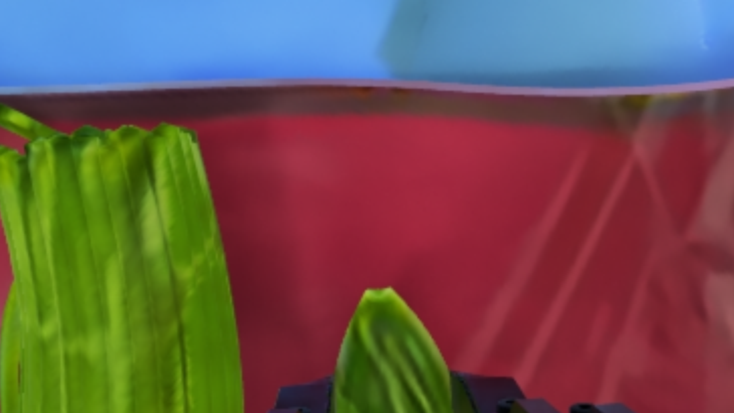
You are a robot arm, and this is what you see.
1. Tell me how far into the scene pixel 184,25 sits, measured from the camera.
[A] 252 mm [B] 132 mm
[A]
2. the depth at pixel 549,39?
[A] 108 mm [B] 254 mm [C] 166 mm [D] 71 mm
[B]
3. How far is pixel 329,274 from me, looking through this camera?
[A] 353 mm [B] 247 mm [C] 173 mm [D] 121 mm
[B]
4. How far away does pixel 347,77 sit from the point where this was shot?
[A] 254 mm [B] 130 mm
[A]
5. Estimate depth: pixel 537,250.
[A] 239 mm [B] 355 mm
[A]
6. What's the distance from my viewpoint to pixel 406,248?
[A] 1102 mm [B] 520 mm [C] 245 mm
[C]
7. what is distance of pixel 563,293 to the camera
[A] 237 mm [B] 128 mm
[A]
